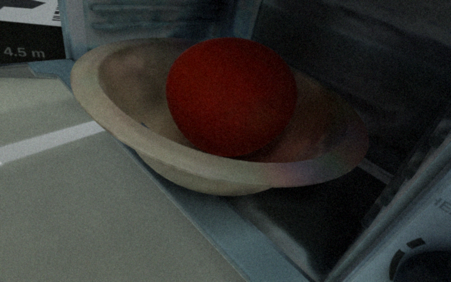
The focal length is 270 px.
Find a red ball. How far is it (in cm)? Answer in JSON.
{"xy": [241, 97], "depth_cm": 13.3}
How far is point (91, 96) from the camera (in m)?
0.116
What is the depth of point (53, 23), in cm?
26.6
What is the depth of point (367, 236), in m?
0.098
